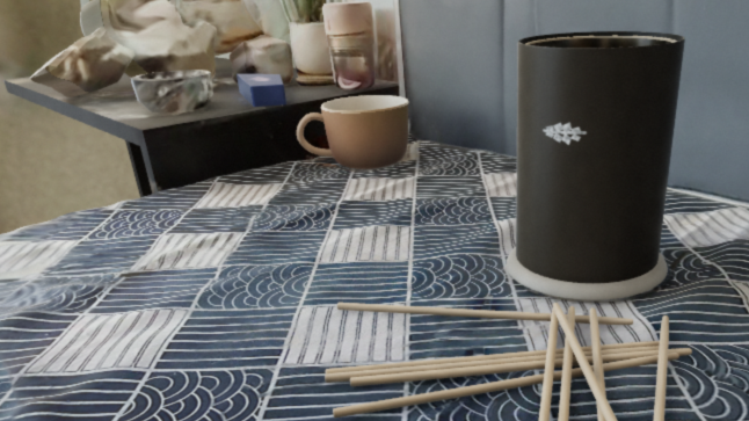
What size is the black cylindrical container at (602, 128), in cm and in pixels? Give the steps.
True size ≈ 19.9 cm
Edge pixels: (588, 300), (601, 31)
Apparent size = √((601 - 588)² + (300 - 31)²) = 269 px
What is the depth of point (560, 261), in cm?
45.8
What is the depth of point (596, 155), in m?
0.419
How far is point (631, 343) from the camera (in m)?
0.395
